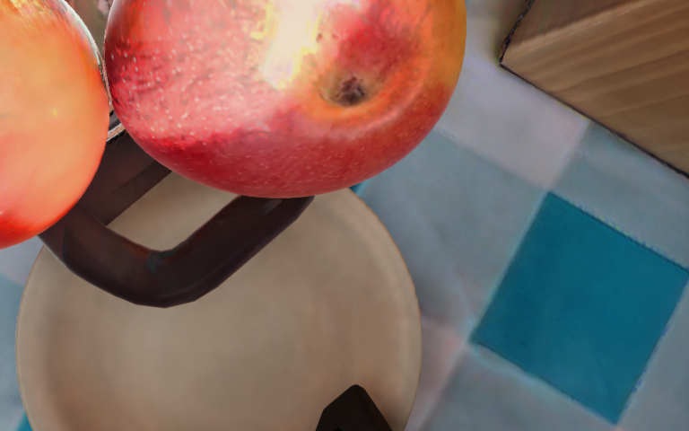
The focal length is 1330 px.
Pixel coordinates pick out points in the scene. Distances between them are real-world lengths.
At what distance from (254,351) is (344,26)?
15.2 cm

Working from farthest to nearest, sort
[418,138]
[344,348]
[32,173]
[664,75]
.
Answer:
[344,348] → [664,75] → [418,138] → [32,173]

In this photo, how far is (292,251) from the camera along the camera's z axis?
16.11 inches

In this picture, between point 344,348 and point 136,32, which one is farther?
point 344,348

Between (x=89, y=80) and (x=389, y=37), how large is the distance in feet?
0.225

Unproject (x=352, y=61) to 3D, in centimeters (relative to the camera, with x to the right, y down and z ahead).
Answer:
(0.2, -3.4, 28.9)

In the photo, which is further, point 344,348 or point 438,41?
point 344,348

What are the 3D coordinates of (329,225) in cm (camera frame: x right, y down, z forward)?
(-0.4, 0.3, 39.3)

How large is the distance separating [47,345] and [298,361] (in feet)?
0.259

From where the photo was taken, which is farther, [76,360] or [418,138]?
[76,360]

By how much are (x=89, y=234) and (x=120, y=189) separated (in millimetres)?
15

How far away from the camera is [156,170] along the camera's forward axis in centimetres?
35.4

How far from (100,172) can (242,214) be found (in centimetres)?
4.0

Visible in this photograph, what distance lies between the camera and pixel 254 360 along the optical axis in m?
0.412

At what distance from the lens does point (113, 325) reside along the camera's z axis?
1.323ft

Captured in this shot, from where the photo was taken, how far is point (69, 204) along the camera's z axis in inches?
12.12

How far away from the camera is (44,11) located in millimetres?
293

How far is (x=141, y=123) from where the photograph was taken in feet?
0.991

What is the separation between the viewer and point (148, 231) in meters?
0.400

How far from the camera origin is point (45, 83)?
286mm

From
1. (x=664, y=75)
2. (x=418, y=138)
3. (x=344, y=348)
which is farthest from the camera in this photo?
(x=344, y=348)

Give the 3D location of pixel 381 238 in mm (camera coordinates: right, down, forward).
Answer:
(11, 7, 384)

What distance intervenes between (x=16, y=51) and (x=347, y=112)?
7.2 cm
